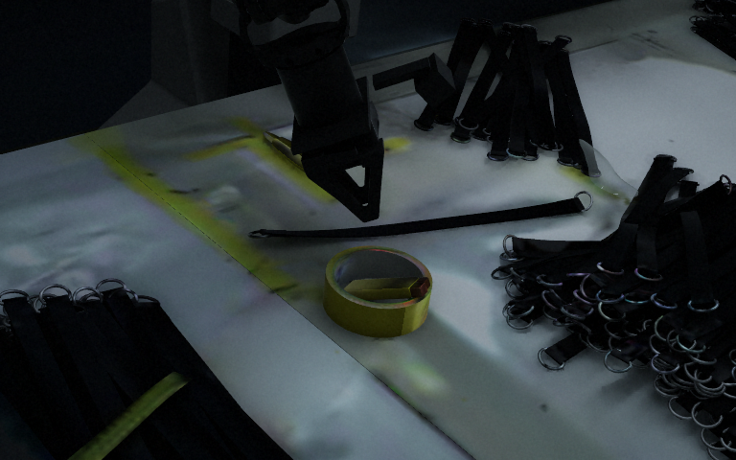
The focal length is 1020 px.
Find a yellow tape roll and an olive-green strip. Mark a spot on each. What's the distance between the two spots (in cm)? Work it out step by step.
Yellow tape roll: at (391, 260), depth ≈ 89.9 cm
Olive-green strip: at (155, 392), depth ≈ 69.7 cm
Difference across the image ≈ 18.6 cm
Depth difference = 89.9 − 69.7 = 20.2 cm
Straight-line distance = √(difference across the image² + depth difference²) = √(18.6² + 20.2²) = 27.5 cm
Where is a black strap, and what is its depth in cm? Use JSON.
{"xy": [458, 77], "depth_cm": 129.5}
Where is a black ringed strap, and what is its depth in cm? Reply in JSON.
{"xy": [566, 203], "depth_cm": 105.1}
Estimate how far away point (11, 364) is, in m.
0.733
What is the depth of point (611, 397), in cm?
81.3
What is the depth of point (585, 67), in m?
1.388
